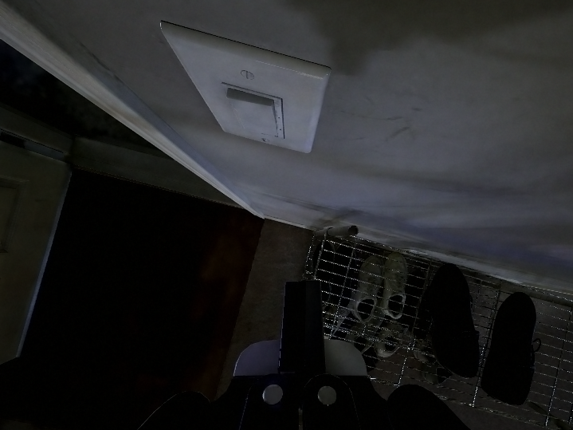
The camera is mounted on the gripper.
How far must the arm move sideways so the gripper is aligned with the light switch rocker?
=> 0.028 m to the left
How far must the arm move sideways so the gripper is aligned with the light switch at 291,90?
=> 0.006 m to the left
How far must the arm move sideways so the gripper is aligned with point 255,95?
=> 0.027 m to the left
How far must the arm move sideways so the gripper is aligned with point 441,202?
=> 0.158 m to the right
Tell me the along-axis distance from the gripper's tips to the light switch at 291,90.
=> 0.084 m
